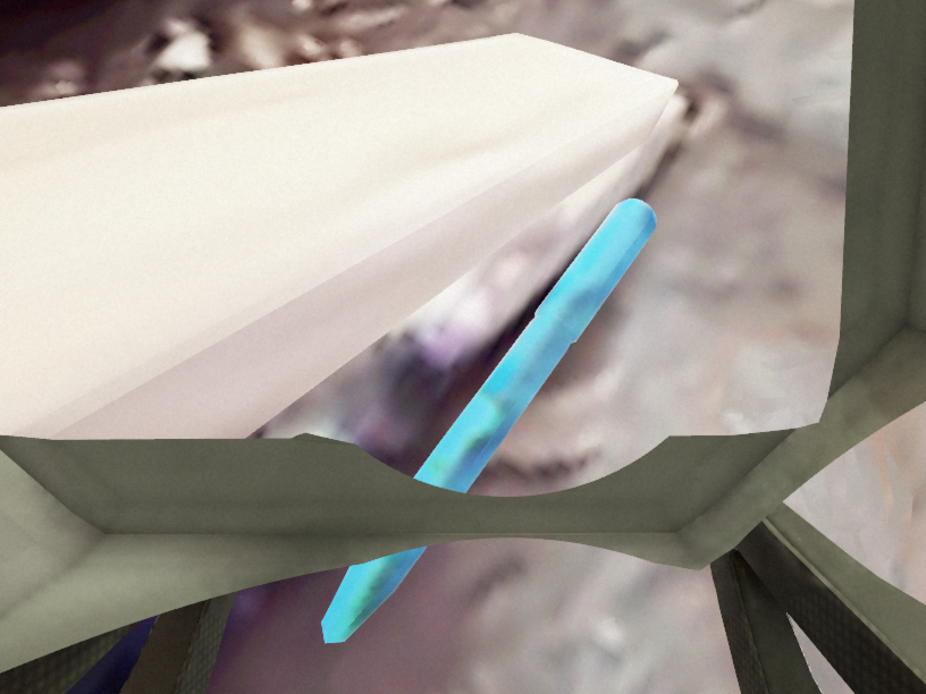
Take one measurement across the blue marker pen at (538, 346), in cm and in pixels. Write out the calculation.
Real span: about 1.1 cm
Opposite edges: (520, 334), (558, 361)
Apparent span = sqrt((558 - 520)^2 + (361 - 334)^2) = 47 px
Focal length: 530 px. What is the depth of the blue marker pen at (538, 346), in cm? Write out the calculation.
Depth = focal length * real span / apparent span = 530 * 1.1 / 47 = 12.4 cm
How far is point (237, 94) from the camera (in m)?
0.101
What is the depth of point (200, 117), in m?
0.090
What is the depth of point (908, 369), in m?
0.015
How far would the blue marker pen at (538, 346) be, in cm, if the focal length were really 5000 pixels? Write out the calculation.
Depth = focal length * real span / apparent span = 5000 * 1.1 / 47 = 117.0 cm
